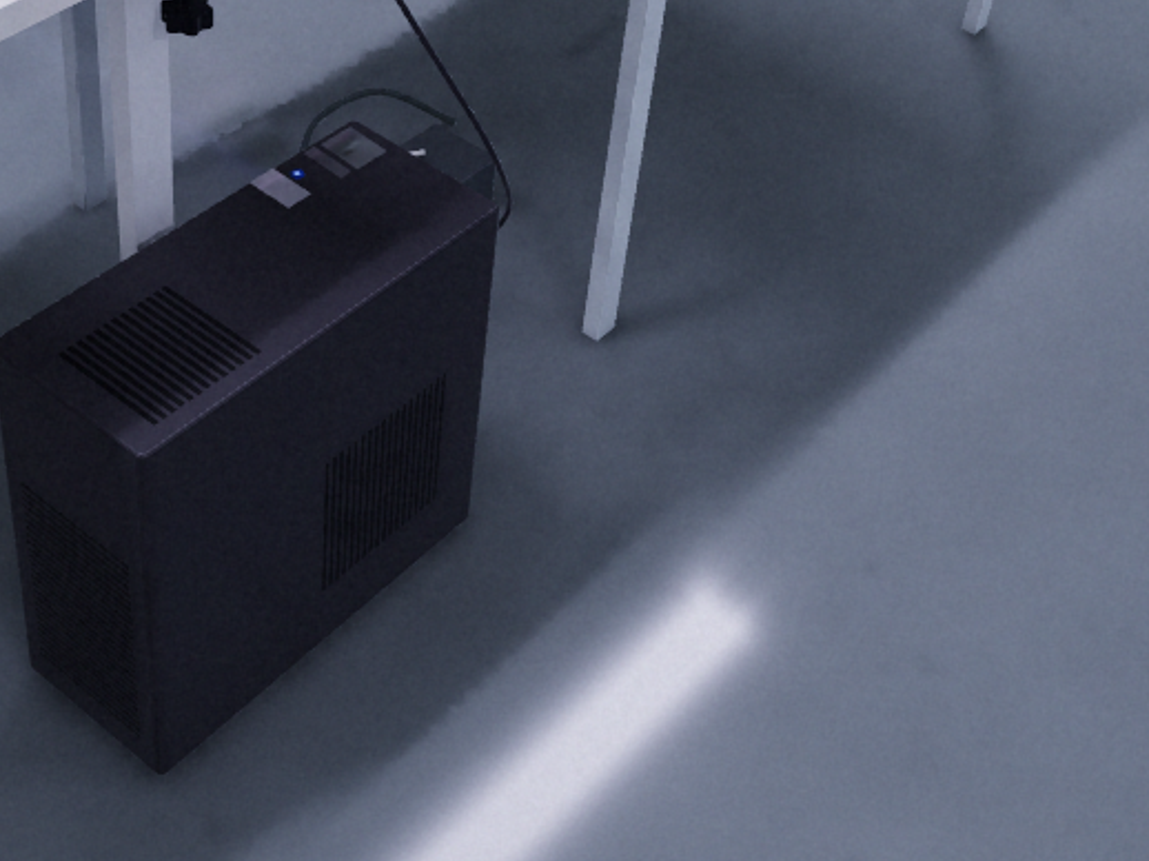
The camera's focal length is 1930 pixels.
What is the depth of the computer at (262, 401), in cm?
167.8
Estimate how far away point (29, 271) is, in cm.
219.2
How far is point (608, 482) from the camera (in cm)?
202.0
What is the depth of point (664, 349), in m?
2.18
